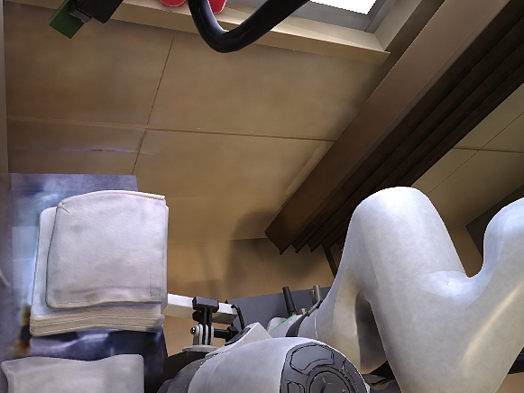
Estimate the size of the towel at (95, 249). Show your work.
Actual size ≈ 16.5 cm
Edges: (48, 248), (166, 251)
Size in the image = √((166 − 48)² + (251 − 248)²) = 118 px
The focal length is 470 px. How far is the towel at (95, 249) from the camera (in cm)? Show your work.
Distance = focal length × actual size ÷ size in the image = 470 × 16.5 ÷ 118 = 65.7 cm
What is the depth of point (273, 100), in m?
1.131
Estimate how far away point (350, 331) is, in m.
0.570
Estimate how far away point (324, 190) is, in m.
1.390
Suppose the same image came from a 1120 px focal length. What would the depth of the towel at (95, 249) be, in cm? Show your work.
Distance = focal length × actual size ÷ size in the image = 1120 × 16.5 ÷ 118 = 156.6 cm
